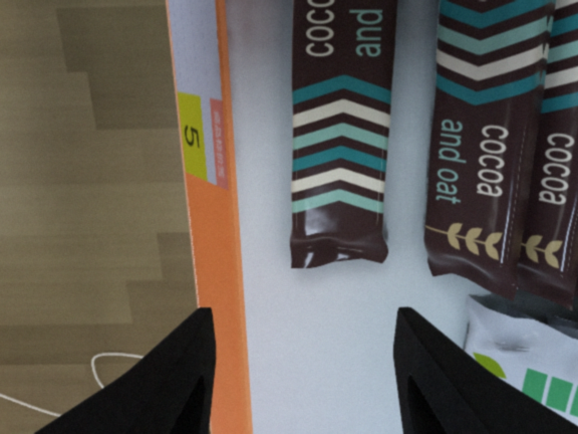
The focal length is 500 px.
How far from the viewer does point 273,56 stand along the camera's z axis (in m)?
0.179

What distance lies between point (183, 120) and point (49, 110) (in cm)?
104.9

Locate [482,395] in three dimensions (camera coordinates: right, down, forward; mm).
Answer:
(27, 25, 71)

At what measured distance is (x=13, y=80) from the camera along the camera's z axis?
3.565ft

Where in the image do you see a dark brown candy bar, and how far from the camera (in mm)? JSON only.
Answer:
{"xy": [328, 94], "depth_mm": 168}

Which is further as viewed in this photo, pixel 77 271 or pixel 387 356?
pixel 77 271

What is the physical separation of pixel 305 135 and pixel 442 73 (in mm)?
51

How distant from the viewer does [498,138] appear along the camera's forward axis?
0.163 m

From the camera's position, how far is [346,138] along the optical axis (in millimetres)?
173

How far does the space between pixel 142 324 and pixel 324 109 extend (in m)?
1.240

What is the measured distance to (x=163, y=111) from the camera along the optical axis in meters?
1.104

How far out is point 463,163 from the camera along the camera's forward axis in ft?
0.572

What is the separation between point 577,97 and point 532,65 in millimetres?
19

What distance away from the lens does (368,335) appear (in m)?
0.221

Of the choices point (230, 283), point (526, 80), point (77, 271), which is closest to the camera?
point (526, 80)

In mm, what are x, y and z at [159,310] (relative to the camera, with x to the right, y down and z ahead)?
(-331, 239, 1289)

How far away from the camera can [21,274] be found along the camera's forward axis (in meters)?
1.258

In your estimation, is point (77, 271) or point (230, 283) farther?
point (77, 271)
